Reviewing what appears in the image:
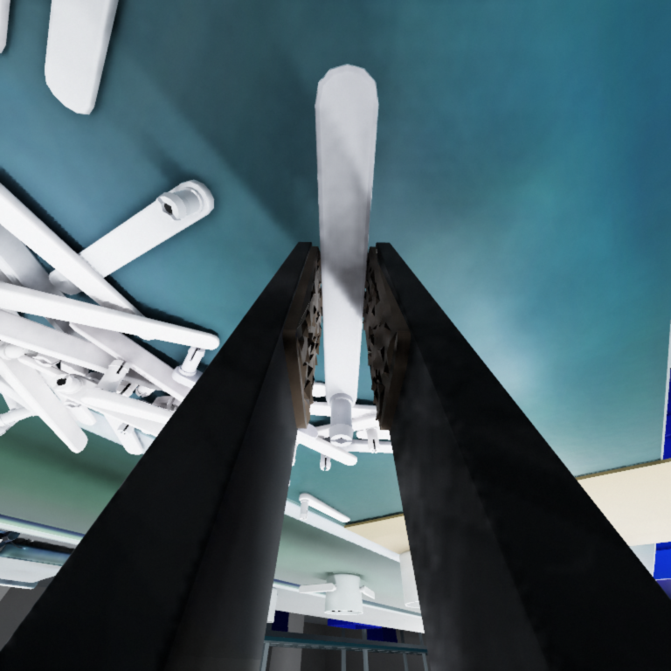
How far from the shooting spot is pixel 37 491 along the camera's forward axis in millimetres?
319

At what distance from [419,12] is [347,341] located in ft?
0.345

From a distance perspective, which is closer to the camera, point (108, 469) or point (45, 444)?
point (45, 444)

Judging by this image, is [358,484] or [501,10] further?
[358,484]

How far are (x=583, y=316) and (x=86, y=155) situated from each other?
0.255 m

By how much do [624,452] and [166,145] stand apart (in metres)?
0.406

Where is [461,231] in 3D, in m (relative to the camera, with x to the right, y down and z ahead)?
(0.059, -0.049, 0.114)

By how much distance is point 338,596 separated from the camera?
54.8 cm

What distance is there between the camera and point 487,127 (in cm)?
9.2

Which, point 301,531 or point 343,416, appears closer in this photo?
point 343,416

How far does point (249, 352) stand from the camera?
3.1 centimetres

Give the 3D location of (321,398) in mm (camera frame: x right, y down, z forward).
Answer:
(-11, 49, 187)

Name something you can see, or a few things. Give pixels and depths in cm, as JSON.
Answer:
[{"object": "white bar", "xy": [357, 99], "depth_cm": 5.0}]

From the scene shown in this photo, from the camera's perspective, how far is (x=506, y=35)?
7.8cm

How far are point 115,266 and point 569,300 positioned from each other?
0.239 m

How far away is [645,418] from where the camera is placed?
0.198 metres

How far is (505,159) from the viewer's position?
9.7 centimetres

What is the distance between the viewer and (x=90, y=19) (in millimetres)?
75
